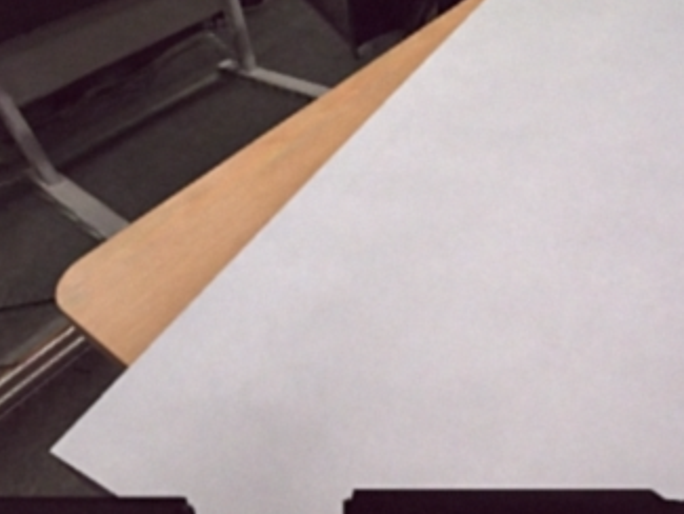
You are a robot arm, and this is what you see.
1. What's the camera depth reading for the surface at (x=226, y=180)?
30.4 cm.
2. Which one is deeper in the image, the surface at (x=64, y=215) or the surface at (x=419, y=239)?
The surface at (x=64, y=215).
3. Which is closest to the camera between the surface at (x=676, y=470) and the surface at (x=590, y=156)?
The surface at (x=676, y=470).
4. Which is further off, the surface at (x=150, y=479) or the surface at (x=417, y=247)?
The surface at (x=417, y=247).
